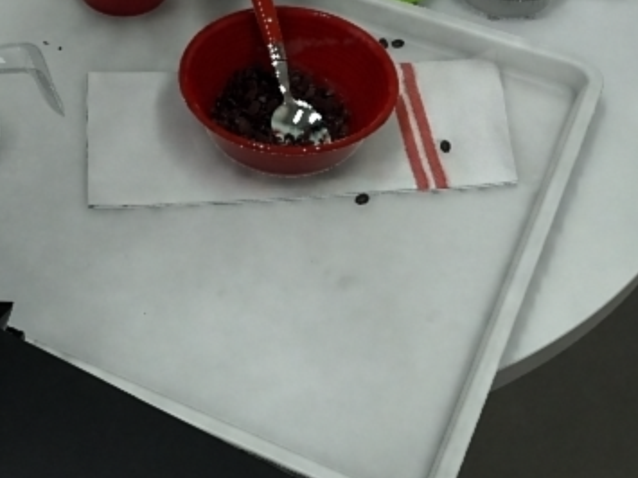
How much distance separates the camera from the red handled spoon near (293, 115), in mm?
885
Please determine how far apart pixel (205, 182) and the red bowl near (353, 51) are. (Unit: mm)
160
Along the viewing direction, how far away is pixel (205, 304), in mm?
786
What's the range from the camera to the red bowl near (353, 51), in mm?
902
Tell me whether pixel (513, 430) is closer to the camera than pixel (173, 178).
No
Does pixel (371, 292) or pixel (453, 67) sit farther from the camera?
pixel (453, 67)
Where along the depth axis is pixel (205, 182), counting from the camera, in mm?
853
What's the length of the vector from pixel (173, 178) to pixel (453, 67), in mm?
265
